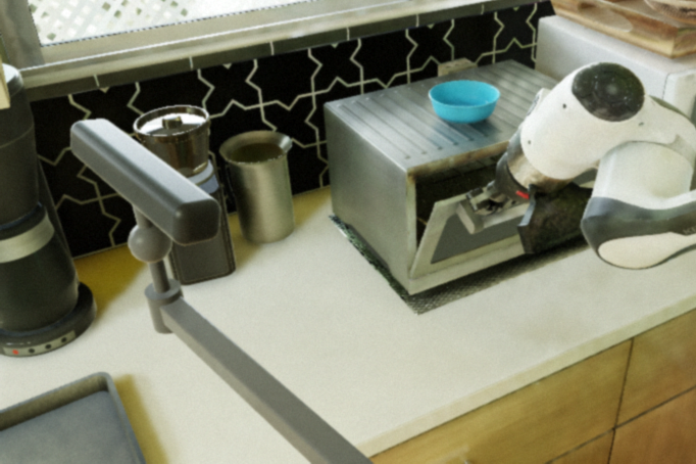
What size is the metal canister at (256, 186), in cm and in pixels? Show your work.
Physical size ≈ 21.3 cm
Edges: (254, 131), (259, 244)
Size in the image = √((259 - 254)² + (244 - 131)²) = 113 px
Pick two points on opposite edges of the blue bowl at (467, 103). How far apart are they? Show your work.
Physical size ≈ 10.5 cm
Edges: (431, 102), (496, 102)
Size in the image = 496 - 431 = 65 px
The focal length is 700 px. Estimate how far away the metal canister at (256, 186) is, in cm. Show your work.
Distance from the camera = focal length × physical size / size in the image = 700 × 21.3 / 113 = 131.9 cm
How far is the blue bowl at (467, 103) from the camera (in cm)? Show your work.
Distance from the camera = focal length × physical size / size in the image = 700 × 10.5 / 65 = 113.1 cm
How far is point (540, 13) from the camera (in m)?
1.565
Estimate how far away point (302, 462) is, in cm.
90.6
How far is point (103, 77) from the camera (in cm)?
118.0
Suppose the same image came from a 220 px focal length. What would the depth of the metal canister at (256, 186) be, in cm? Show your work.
Distance from the camera = focal length × physical size / size in the image = 220 × 21.3 / 113 = 41.5 cm
